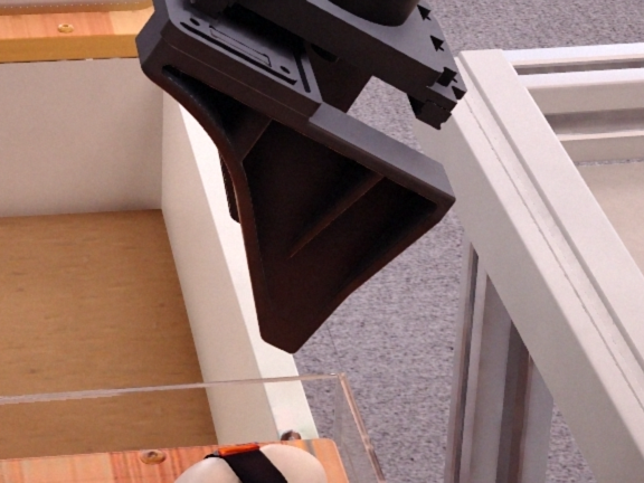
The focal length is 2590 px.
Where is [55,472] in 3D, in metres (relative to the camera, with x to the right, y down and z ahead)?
(-0.089, 0.077, 0.862)

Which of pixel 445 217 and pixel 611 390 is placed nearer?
pixel 611 390

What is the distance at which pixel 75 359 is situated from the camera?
3.604ft

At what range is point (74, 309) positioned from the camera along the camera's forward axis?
1129 millimetres

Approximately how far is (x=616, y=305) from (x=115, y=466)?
0.218m

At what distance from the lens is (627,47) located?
117.3cm

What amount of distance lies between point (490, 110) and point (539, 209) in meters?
0.086

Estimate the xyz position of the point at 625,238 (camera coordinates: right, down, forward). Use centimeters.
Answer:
(12.9, -0.1, 110.3)

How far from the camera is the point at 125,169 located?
118.7cm

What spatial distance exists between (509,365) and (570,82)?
6.02 inches

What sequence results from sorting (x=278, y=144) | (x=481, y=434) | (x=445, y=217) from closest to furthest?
(x=278, y=144), (x=481, y=434), (x=445, y=217)

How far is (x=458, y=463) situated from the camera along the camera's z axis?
1268mm

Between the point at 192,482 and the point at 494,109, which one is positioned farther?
the point at 494,109

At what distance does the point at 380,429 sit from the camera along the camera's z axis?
183.3 cm

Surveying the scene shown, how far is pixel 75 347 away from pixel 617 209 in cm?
24.2

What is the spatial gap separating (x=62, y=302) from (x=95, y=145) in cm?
8.4

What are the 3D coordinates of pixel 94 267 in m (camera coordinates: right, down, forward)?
(-0.101, 0.012, 1.157)

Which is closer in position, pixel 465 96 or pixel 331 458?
pixel 331 458

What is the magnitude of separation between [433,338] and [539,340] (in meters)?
0.938

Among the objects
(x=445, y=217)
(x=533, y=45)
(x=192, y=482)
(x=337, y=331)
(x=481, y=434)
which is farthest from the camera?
(x=533, y=45)

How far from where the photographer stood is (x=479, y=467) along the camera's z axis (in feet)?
4.044

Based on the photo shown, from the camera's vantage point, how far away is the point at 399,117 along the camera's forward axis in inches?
88.56

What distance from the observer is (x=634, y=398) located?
923 millimetres
